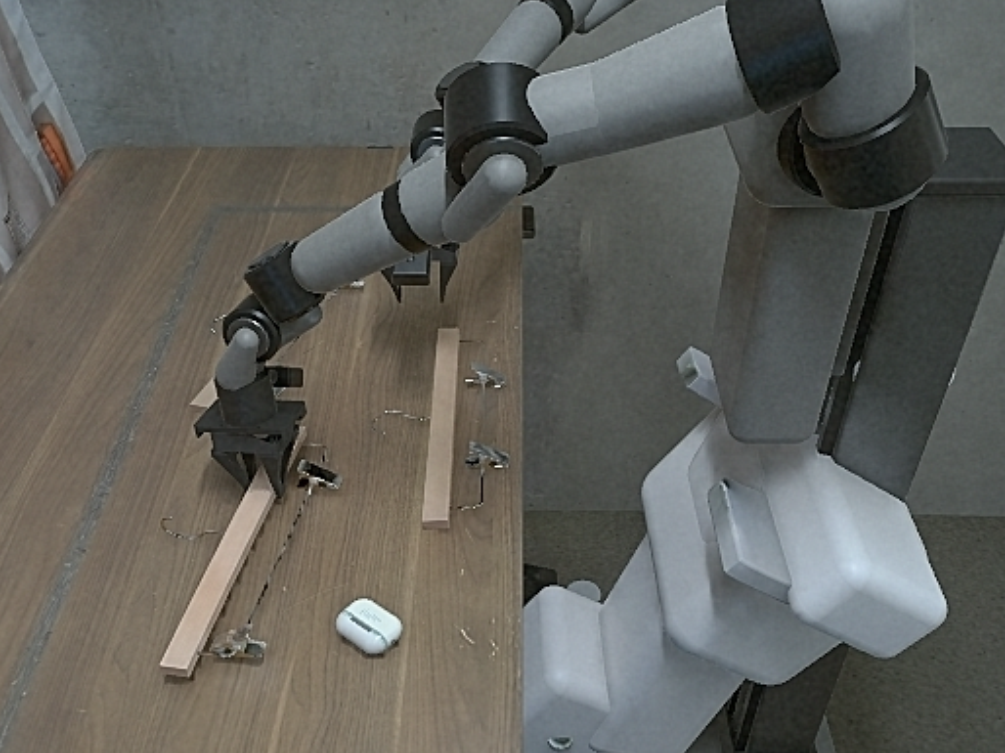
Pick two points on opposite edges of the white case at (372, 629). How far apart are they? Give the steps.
True span ≈ 5.8 cm
Edge pixels: (344, 610), (392, 642)
Span in the image = √((392 − 344)² + (642 − 610)²) = 58 px
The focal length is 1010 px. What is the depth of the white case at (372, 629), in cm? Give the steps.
Depth = focal length × true span ÷ span in the image = 1010 × 5.8 ÷ 58 = 101.0 cm
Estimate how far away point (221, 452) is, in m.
1.049
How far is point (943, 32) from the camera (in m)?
1.608
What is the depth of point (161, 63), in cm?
167.1
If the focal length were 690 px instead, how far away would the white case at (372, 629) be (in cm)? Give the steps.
Depth = focal length × true span ÷ span in the image = 690 × 5.8 ÷ 58 = 69.0 cm
